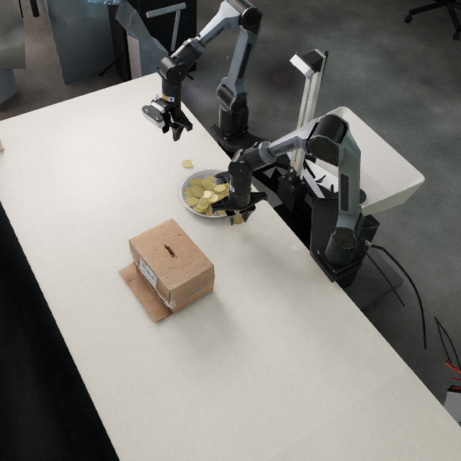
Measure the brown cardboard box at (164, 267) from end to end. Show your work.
True size: about 22.5 cm
Edges: (139, 233), (190, 302)
Size in the image = sqrt((190 - 139)^2 + (302 - 233)^2) = 86 px
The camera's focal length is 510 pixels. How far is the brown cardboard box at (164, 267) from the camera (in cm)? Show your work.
Depth = focal length * true size / size in the image = 510 * 22.5 / 86 = 133.4 cm
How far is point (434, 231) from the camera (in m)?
2.519
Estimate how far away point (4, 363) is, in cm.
197.7
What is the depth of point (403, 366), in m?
1.261
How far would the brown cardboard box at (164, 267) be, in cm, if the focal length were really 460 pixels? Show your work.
Depth = focal length * true size / size in the image = 460 * 22.5 / 86 = 120.3 cm
